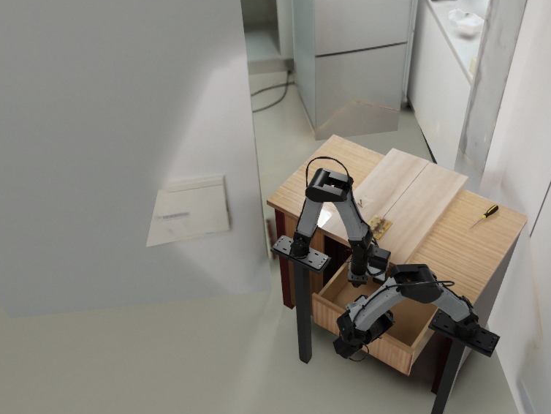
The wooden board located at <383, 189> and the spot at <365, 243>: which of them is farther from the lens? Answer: the wooden board located at <383, 189>
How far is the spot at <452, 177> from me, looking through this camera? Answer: around 2.38 m
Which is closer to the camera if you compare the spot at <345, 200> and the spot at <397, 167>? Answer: the spot at <345, 200>
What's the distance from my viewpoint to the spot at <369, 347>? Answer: around 2.08 m
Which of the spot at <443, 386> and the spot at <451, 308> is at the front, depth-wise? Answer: the spot at <451, 308>
